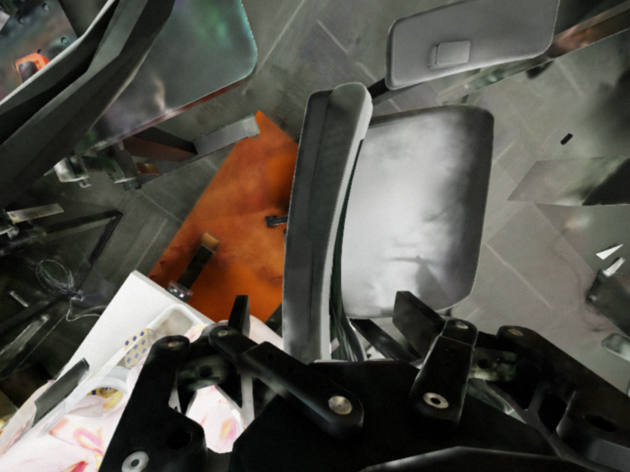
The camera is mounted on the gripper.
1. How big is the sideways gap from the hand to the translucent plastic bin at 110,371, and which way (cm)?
24.5 cm to the left
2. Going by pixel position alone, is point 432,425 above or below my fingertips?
below
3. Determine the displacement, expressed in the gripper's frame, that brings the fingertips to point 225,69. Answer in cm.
7.2 cm to the left, then 17.2 cm up, then 15.9 cm forward
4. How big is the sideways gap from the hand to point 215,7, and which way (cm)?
7.8 cm to the left
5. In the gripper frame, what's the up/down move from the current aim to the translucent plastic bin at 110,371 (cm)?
17.3 cm down
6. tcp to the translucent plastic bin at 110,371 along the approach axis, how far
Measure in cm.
14.4 cm
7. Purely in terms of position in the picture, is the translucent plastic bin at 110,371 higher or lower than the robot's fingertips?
lower
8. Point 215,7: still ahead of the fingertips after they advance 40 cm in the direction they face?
no
